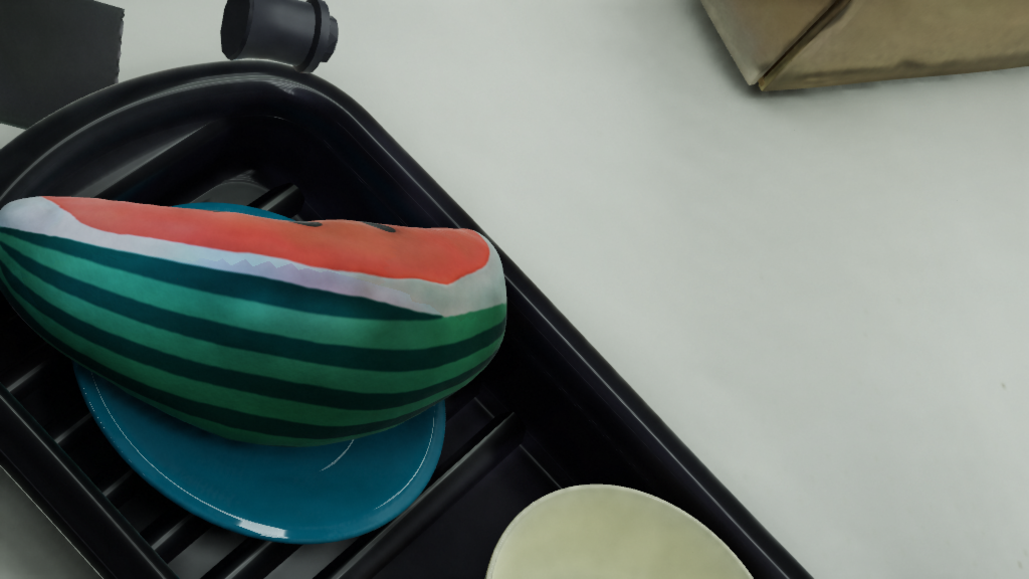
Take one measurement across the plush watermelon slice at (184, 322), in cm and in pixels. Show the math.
Actual size ≈ 11.8 cm
Edges: (13, 308), (499, 348)
Size in pixels = √((499 − 13)² + (348 − 308)²) = 488 px
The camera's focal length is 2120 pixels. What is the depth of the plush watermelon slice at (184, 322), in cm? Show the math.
Distance from the camera = focal length × actual size ÷ size in pixels = 2120 × 11.8 ÷ 488 = 51.3 cm
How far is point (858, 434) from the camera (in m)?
0.626
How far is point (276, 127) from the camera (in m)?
0.558
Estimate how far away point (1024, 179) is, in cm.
73.3
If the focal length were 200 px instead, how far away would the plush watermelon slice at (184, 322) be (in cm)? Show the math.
Distance from the camera = focal length × actual size ÷ size in pixels = 200 × 11.8 ÷ 488 = 4.8 cm
